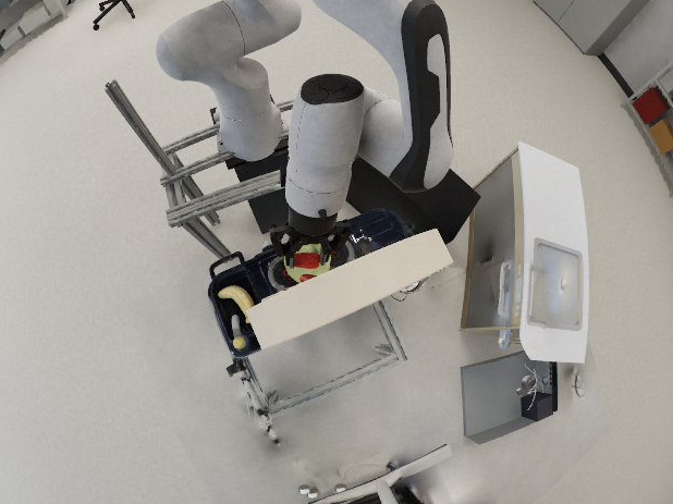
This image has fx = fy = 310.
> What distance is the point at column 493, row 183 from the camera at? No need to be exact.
Estimated at 113 centimetres.
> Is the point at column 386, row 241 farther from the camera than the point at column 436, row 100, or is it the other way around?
My answer is the point at column 386, row 241.
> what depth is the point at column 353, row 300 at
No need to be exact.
I'd say 28 centimetres.
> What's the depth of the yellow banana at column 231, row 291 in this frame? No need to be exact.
61 centimetres or so.
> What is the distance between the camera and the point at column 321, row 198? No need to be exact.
The camera is 39 centimetres from the point at column 321, row 198.
